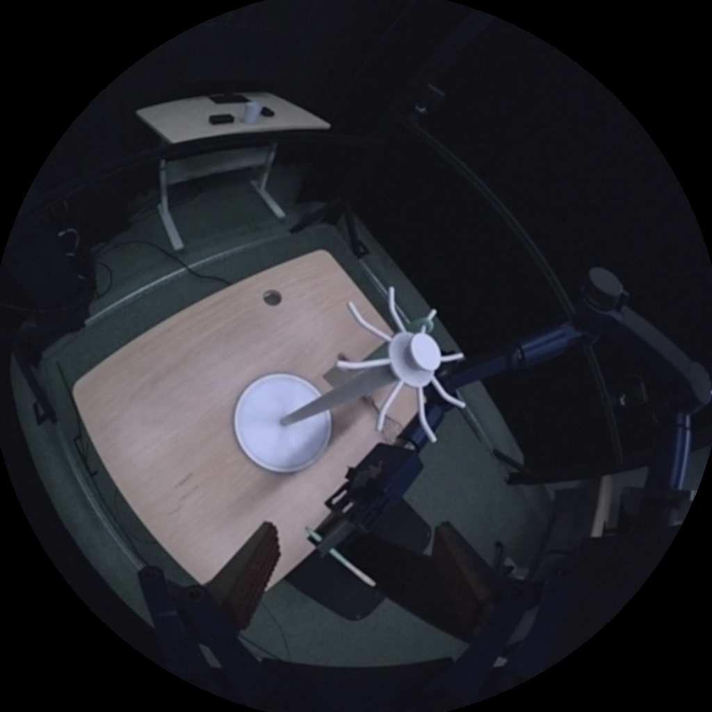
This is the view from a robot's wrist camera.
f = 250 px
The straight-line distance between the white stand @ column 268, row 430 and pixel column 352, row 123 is one hundred seventy-one centimetres.
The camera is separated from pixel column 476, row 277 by one hundred forty-five centimetres.
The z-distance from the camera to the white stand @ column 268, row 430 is forty-eight centimetres.
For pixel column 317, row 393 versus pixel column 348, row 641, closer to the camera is pixel column 317, row 393.
